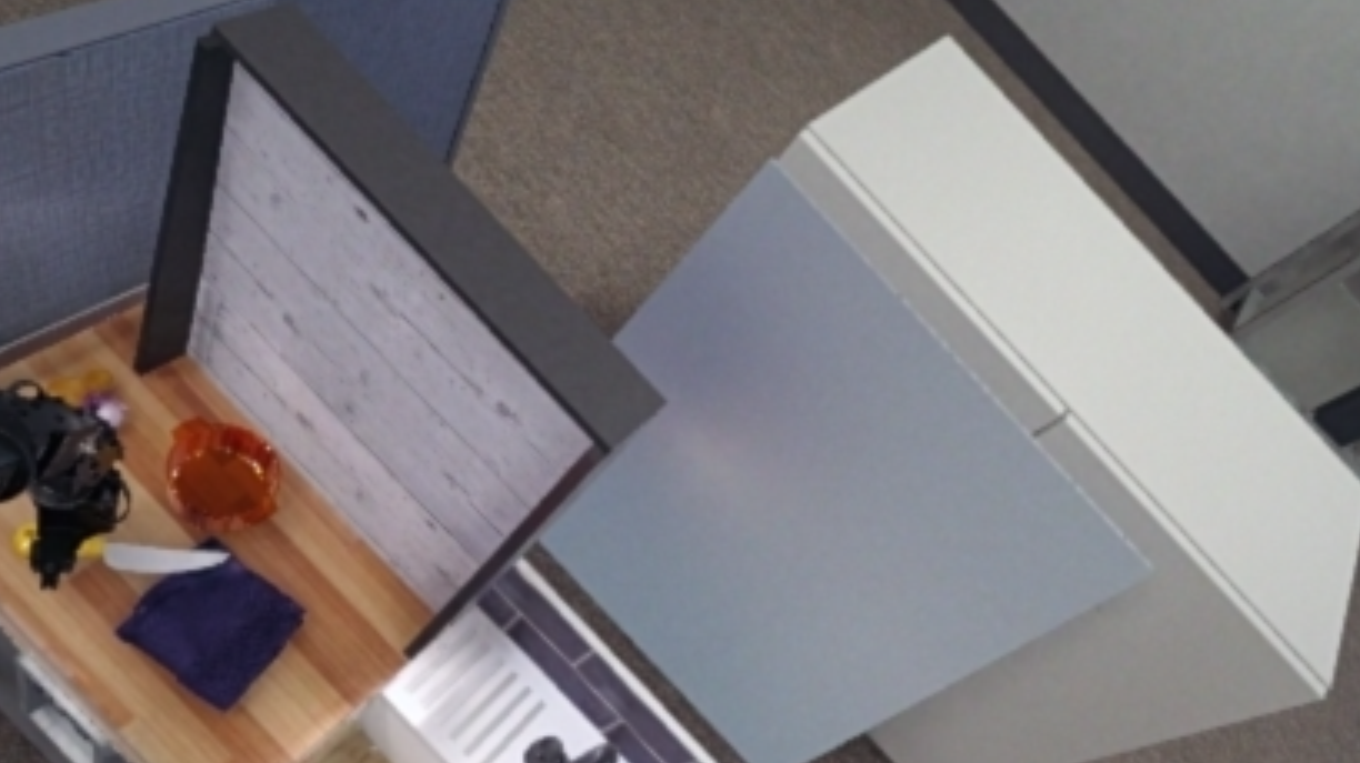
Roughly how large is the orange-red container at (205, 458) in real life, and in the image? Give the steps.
Real size ≈ 9.4 cm
Edge pixels: (223, 423), (223, 533)
Size in the image = 533 − 423 = 110 px
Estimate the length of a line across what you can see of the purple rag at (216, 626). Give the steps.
Real size ≈ 10.8 cm
Edge pixels: (156, 580), (267, 666)
Size in the image = √((267 − 156)² + (666 − 580)²) = 140 px
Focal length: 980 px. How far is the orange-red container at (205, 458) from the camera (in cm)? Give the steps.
Distance from the camera = focal length × real size / size in the image = 980 × 9.4 / 110 = 83.7 cm
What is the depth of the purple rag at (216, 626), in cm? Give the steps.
Distance from the camera = focal length × real size / size in the image = 980 × 10.8 / 140 = 75.6 cm
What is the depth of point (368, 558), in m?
0.862
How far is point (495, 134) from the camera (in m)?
1.914
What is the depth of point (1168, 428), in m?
1.227
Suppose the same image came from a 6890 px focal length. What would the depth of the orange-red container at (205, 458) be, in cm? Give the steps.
Distance from the camera = focal length × real size / size in the image = 6890 × 9.4 / 110 = 588.8 cm
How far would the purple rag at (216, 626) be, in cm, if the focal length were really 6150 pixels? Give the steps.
Distance from the camera = focal length × real size / size in the image = 6150 × 10.8 / 140 = 474.4 cm
